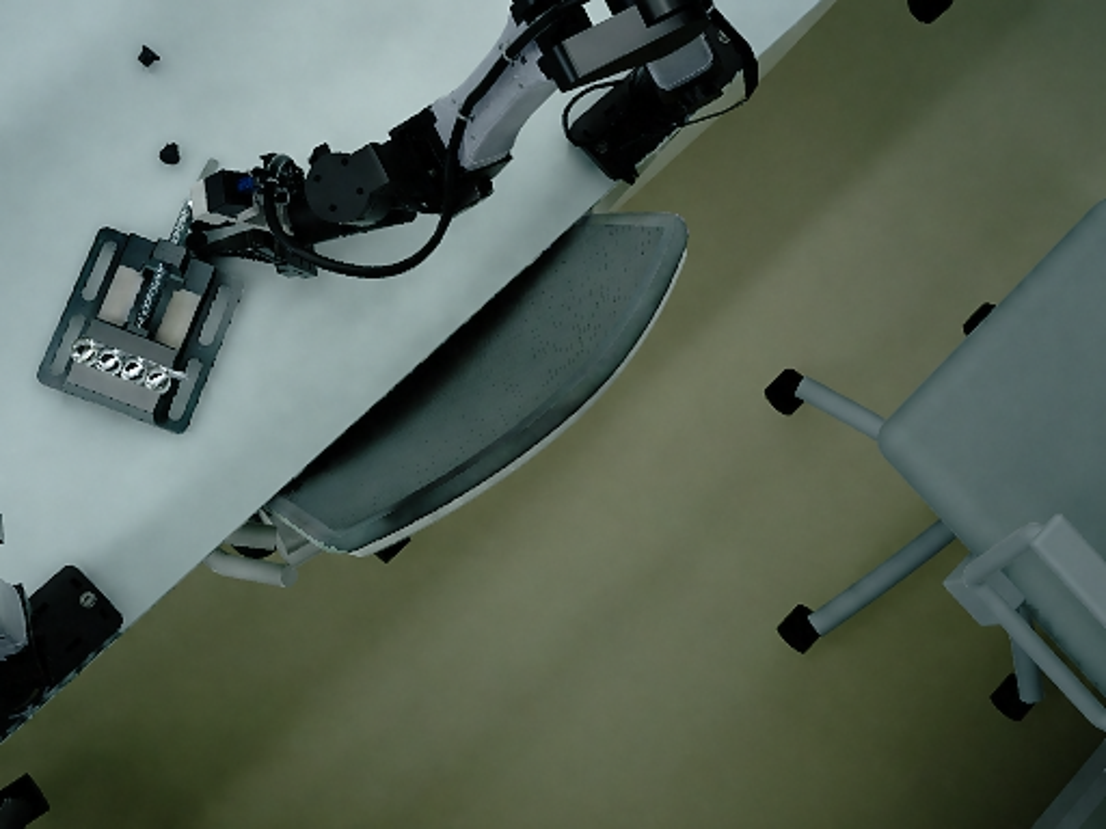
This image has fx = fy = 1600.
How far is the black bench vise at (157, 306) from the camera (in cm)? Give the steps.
Physical span ≈ 13.4 cm
Edges: (79, 275), (224, 334)
Apparent span = √((224 − 79)² + (334 − 275)²) = 157 px
Distance = focal length × physical span ÷ apparent span = 1600 × 13.4 ÷ 157 = 136.6 cm
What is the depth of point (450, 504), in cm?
132.7
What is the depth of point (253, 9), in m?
1.493
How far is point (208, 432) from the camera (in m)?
1.417
